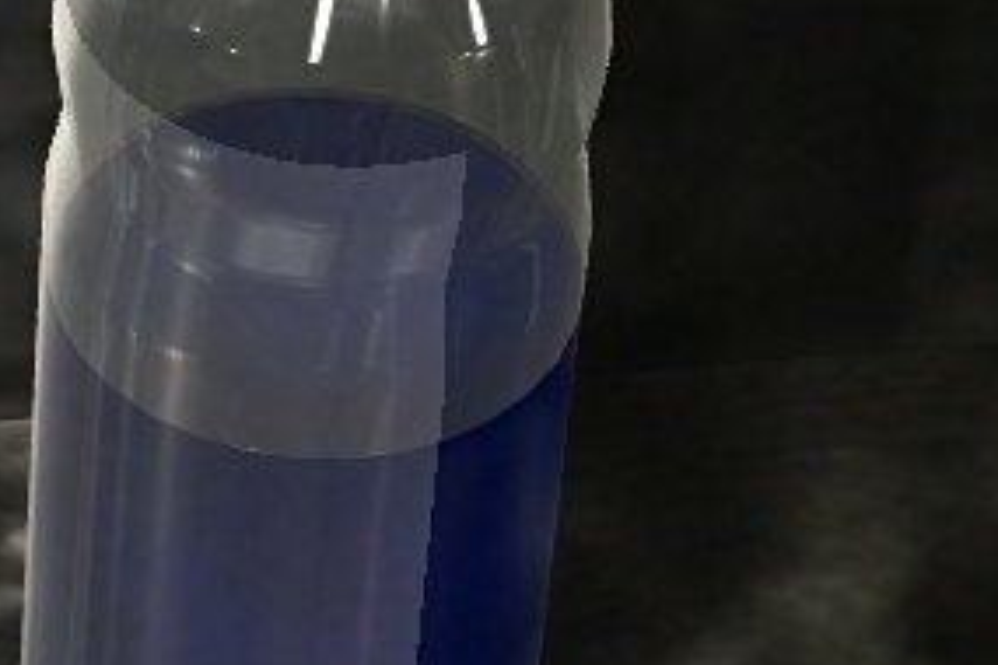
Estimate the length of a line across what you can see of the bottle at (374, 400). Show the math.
Physical size ≈ 6.2 cm
Edges: (35, 381), (570, 411)
Size in the image = √((570 − 35)² + (411 − 381)²) = 536 px
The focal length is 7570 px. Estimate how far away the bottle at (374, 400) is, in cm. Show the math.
Distance = focal length × physical size / size in the image = 7570 × 6.2 / 536 = 87.6 cm
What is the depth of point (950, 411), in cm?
99.5
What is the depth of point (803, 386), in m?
0.997
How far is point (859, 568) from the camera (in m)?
0.974
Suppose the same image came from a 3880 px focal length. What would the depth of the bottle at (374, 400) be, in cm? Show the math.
Distance = focal length × physical size / size in the image = 3880 × 6.2 / 536 = 44.9 cm
